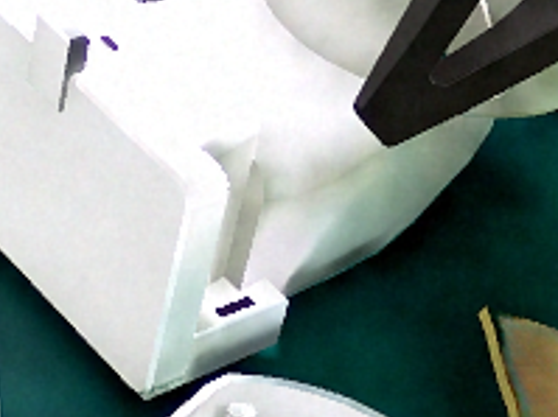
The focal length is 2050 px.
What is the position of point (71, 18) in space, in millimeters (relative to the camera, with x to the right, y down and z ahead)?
(-44, -41, 436)

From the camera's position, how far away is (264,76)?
461 millimetres

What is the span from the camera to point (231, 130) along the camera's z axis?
1.376 feet

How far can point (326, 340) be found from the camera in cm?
46.9

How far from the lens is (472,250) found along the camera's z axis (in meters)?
0.503

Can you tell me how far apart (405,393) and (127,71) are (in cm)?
9.9

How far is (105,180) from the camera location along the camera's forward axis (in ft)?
1.374

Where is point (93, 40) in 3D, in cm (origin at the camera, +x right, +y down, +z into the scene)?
(-3.9, -3.5, 43.1)

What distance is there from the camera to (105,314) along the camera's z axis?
43.3 cm

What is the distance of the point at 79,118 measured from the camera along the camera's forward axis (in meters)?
0.419

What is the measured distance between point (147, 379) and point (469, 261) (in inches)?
4.14

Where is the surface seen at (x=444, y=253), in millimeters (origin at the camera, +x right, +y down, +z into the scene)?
(40, 11, 500)

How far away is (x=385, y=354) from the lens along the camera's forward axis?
469mm

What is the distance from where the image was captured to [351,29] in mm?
456
